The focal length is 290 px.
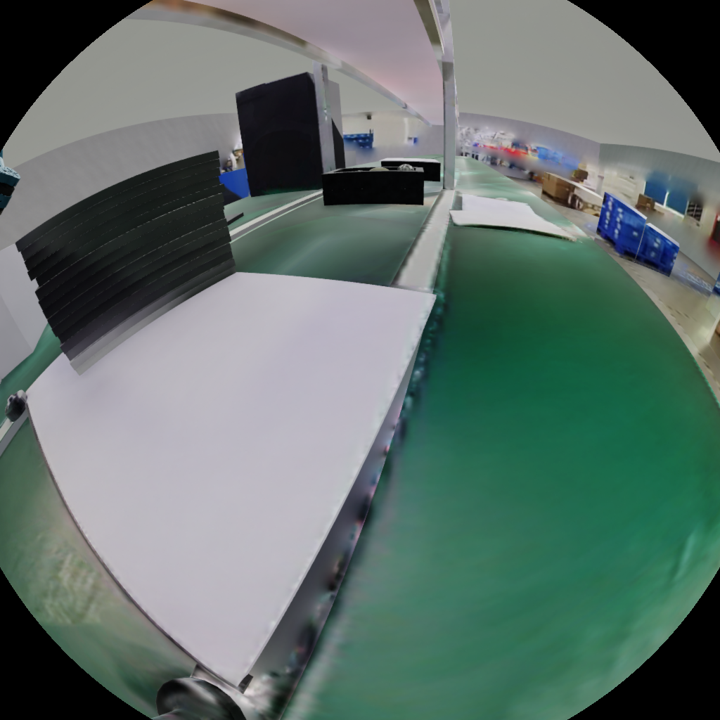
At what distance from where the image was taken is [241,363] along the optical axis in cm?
21.7

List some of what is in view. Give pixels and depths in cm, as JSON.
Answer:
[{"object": "white rectangular panel", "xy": [221, 534], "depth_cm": 11.8}]

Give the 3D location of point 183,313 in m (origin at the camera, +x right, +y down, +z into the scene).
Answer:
(-0.208, -0.054, 0.291)

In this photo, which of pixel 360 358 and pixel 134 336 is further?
pixel 134 336

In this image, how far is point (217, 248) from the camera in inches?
12.64

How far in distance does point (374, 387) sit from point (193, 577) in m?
0.161

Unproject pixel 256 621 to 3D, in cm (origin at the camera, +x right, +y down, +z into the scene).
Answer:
(-4.7, 11.8, 8.5)

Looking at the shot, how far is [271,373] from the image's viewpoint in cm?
20.7

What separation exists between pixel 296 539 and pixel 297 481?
0.108 ft

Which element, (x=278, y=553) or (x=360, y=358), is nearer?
(x=278, y=553)

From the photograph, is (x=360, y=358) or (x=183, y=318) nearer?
(x=360, y=358)

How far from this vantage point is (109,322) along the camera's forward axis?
237 mm

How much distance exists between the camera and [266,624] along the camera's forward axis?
8.5 centimetres

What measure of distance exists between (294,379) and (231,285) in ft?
0.676

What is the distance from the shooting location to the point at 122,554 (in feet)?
0.322

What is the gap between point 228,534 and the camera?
11.8 cm

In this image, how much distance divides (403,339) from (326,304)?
92mm

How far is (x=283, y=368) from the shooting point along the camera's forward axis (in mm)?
210
